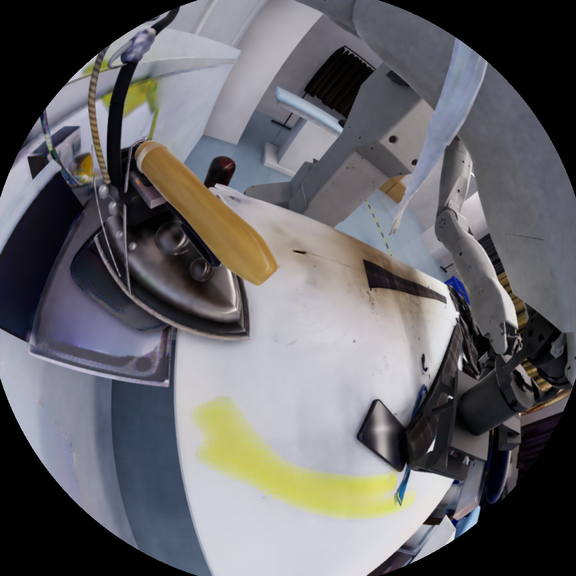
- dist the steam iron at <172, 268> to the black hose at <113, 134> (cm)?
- Somewhere around 14.6 cm.
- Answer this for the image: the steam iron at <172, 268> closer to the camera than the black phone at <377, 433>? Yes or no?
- yes
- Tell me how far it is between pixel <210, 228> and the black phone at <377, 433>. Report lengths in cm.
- Around 34.6 cm.
